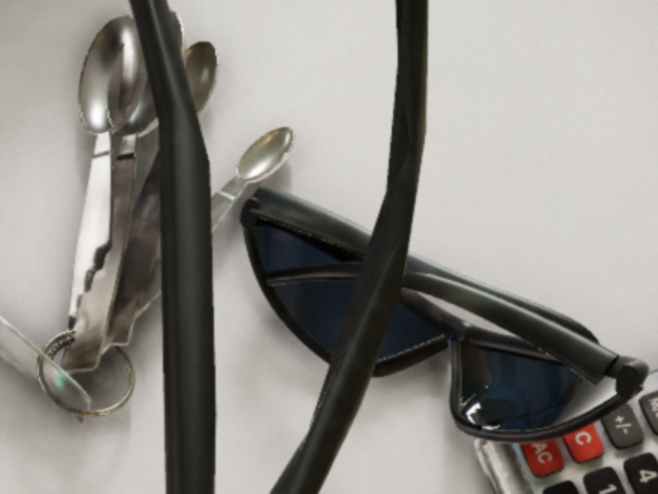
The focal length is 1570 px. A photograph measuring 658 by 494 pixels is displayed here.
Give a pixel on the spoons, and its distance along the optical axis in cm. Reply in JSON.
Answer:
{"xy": [120, 243], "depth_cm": 51.4}

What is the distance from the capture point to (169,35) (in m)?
0.220

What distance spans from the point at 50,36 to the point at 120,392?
0.142 meters

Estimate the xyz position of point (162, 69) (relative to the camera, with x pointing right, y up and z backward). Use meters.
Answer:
(-0.023, 0.024, -0.216)

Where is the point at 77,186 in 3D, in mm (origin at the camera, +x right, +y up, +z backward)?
(-87, 21, -540)

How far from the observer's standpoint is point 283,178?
550 millimetres

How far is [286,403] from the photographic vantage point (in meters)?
0.510

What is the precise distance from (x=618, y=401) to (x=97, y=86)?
218mm

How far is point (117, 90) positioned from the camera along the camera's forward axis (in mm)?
556

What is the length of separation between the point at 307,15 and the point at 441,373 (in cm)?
14.9

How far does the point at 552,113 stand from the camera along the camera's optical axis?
57.4 cm

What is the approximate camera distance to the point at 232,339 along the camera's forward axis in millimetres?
519

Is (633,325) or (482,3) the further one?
(482,3)

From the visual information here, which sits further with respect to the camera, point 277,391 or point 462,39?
point 462,39

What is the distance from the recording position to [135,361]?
20.14 inches

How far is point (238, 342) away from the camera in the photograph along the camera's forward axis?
20.42 inches

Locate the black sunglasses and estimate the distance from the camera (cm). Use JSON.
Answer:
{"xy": [551, 383], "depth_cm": 49.6}

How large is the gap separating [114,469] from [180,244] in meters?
0.306
